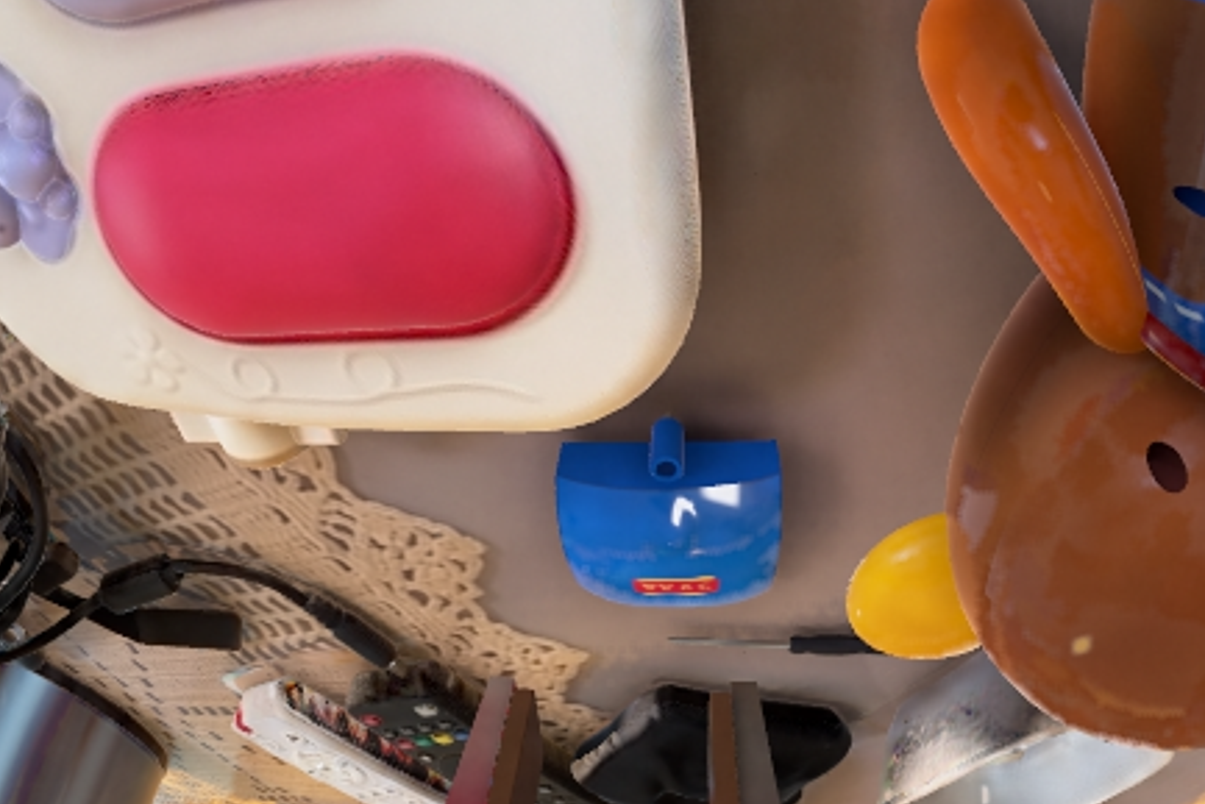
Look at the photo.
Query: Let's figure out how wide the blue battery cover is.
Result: 49 millimetres
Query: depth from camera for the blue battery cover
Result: Around 173 millimetres.
